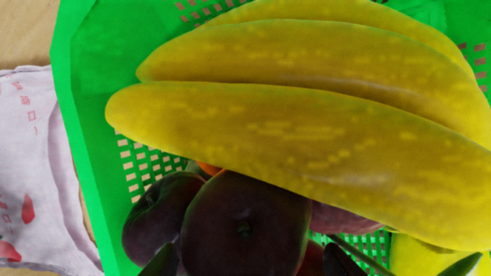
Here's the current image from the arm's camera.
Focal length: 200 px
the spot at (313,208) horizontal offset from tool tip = right 0.035 meters
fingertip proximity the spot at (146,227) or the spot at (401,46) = the spot at (146,227)
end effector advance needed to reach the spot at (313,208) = 0.019 meters
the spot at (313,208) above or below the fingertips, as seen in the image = above
